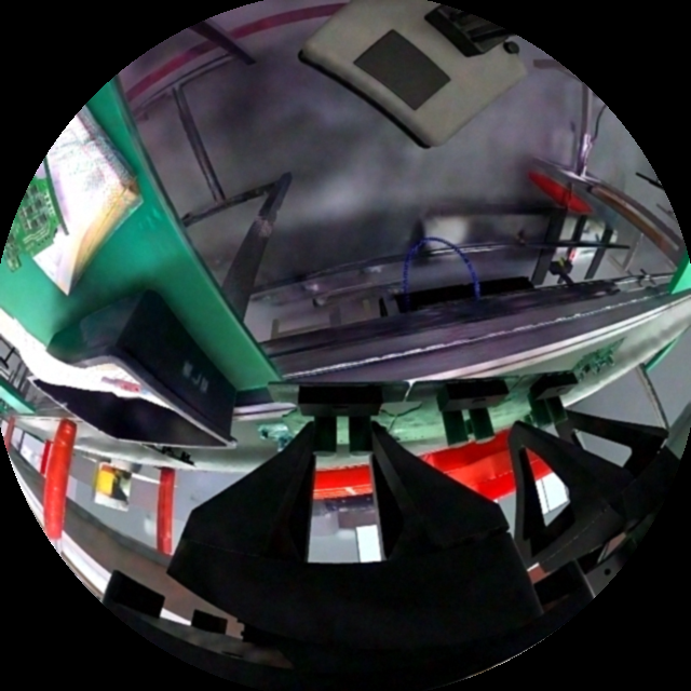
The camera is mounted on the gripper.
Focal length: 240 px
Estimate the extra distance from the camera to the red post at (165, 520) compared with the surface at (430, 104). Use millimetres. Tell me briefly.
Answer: 183mm farther.
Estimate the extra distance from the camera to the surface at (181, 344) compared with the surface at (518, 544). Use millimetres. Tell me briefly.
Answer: 108mm farther.
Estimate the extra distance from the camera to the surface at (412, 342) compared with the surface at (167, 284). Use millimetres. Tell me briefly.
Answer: 139mm farther.
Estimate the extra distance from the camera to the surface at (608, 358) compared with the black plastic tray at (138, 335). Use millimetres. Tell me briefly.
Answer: 191mm farther.
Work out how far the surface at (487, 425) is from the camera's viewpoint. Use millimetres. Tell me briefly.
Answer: That's 98mm.
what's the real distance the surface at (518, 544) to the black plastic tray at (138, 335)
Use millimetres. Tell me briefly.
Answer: Just about 244mm.
